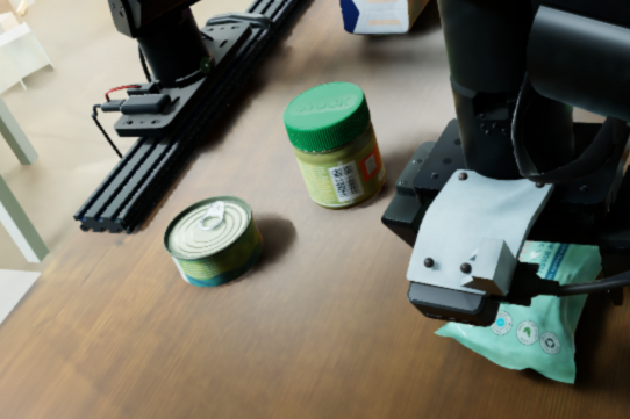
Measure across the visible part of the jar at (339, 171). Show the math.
Real size ≈ 6.4 cm
Endpoints: (305, 183), (381, 157)
Size in the image = sqrt((381 - 305)^2 + (183 - 157)^2) = 80 px
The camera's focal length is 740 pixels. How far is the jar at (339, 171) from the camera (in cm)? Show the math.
Distance = focal length * real size / size in the image = 740 * 6.4 / 80 = 59.2 cm
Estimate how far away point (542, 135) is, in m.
0.359
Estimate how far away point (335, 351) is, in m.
0.503
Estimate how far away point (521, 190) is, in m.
0.370
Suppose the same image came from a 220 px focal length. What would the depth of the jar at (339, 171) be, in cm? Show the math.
Distance = focal length * real size / size in the image = 220 * 6.4 / 80 = 17.6 cm
